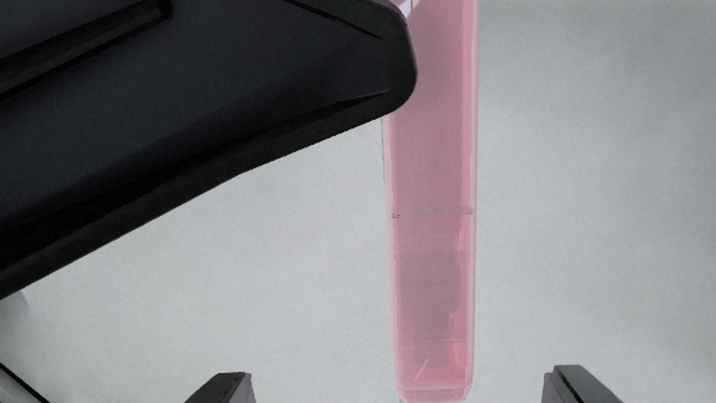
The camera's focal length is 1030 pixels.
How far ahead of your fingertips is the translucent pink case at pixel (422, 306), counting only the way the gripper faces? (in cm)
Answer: Roughly 1.9cm.
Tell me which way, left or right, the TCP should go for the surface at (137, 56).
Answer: Left.
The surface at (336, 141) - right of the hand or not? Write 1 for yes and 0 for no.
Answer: 0
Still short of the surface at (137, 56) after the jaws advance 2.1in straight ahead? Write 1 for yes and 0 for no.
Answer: 0
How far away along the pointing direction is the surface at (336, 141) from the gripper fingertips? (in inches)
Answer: Roughly 7.8in.
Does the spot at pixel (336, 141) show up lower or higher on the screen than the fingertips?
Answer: Higher.
